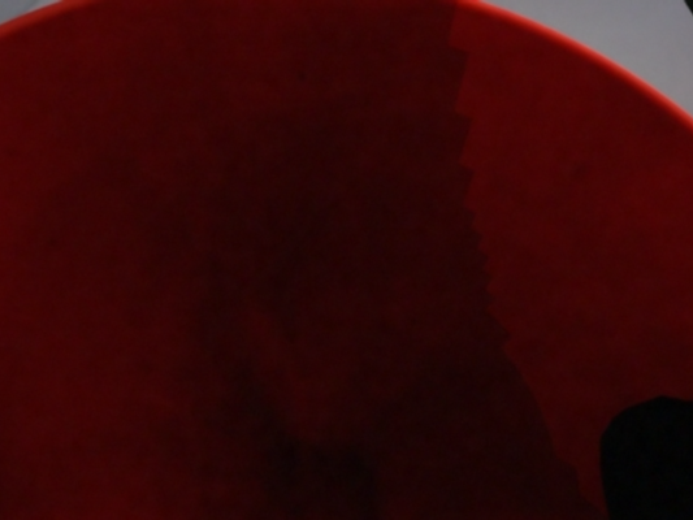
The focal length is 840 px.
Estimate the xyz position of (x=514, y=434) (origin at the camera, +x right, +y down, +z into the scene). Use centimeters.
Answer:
(2.5, 2.6, 12.6)

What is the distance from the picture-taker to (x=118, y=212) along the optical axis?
0.323 feet

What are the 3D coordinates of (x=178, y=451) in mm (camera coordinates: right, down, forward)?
(-28, 32, 139)

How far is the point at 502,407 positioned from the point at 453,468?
18mm

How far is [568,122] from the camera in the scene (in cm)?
7.2

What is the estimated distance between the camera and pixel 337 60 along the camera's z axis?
0.077 m

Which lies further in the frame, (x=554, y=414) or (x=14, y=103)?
(x=554, y=414)

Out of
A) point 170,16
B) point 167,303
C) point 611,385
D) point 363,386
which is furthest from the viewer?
point 363,386

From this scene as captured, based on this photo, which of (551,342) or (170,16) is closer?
(170,16)

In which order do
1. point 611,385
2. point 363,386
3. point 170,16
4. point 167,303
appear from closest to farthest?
point 170,16
point 611,385
point 167,303
point 363,386

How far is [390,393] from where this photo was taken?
145 millimetres

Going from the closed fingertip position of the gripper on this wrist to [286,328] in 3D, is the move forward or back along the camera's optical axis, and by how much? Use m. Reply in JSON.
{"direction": "forward", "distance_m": 0.039}

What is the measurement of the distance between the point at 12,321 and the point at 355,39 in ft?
0.176

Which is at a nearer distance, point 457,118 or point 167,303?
point 457,118

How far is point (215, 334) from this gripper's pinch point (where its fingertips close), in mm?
36

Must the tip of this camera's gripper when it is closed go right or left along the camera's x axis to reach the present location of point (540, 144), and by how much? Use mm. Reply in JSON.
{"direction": "right", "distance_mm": 27}

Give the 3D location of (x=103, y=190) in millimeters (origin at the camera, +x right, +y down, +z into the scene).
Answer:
(-27, -8, 92)

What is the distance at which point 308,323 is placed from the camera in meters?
0.138

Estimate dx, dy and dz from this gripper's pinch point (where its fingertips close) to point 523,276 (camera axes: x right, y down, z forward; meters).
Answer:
(0.031, -0.010, 0.004)

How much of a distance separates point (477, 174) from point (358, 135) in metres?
0.013

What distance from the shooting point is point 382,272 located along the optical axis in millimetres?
125

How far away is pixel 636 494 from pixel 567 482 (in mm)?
21

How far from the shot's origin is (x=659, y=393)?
8.7cm

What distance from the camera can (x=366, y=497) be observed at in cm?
15.6

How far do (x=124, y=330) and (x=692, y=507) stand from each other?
7.7 cm

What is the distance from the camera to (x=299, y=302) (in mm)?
134
